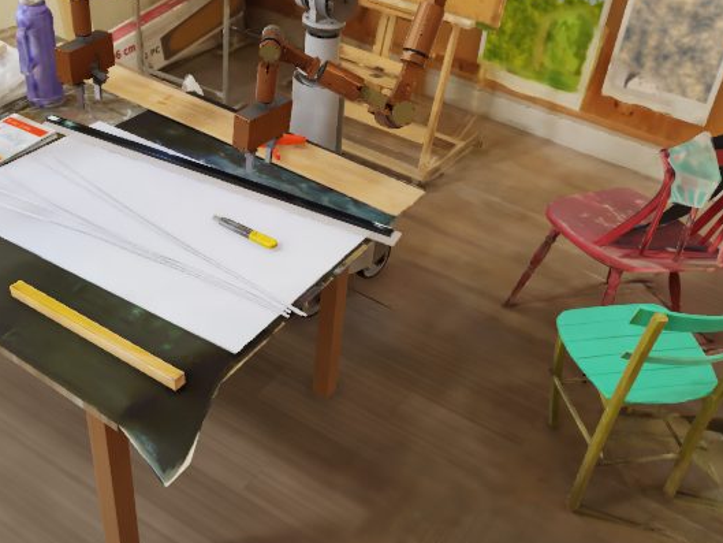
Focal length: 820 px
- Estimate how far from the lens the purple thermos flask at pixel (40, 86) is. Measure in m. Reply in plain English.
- Roughly 2.16 m from the viewpoint.
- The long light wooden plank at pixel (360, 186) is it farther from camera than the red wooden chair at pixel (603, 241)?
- no
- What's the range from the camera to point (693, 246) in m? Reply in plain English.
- Approximately 2.51 m.
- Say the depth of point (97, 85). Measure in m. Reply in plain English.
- Estimated at 2.04 m.
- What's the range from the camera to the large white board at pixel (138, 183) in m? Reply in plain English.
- It's 1.94 m away.
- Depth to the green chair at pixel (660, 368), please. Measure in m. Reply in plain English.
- About 2.07 m.
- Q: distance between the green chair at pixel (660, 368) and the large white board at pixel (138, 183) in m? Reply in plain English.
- Approximately 1.38 m.
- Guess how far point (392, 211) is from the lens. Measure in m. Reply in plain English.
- About 1.95 m from the camera.
